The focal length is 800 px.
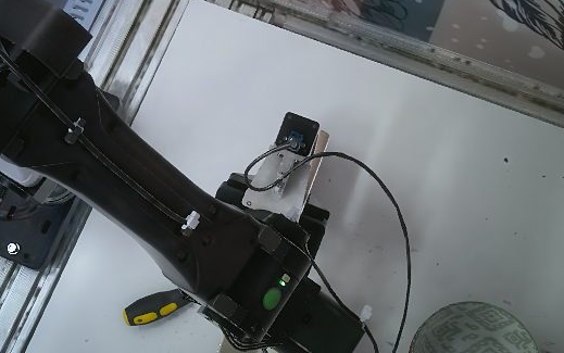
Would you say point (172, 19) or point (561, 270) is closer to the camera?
point (561, 270)

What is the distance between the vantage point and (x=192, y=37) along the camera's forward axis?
895 mm

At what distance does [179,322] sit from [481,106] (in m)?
0.395

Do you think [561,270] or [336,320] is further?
[561,270]

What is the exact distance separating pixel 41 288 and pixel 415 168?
0.410 meters

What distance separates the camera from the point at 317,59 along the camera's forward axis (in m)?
0.886

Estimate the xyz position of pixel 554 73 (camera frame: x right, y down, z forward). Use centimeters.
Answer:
(30.5, -11.6, 89.7)

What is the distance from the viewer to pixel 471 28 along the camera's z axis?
0.878 m

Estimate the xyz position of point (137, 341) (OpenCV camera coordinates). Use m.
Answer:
(-0.146, 0.167, 0.807)

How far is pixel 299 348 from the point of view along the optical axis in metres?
0.618

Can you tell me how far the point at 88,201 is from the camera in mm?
467

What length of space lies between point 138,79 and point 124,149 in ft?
1.485

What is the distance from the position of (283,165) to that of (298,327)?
143 millimetres

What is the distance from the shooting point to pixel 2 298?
830 mm

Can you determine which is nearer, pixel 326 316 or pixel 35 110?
pixel 35 110

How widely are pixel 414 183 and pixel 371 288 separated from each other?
0.399ft

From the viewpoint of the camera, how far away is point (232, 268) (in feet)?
1.703

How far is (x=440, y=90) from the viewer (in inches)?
34.43

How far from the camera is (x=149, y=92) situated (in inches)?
34.57

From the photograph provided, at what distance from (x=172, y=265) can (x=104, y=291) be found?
13.58 inches

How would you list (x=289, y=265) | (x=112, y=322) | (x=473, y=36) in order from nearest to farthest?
(x=289, y=265), (x=112, y=322), (x=473, y=36)

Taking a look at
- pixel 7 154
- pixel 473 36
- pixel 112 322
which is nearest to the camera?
pixel 7 154

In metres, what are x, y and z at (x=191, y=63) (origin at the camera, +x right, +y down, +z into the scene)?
(-0.101, -0.126, 0.887)
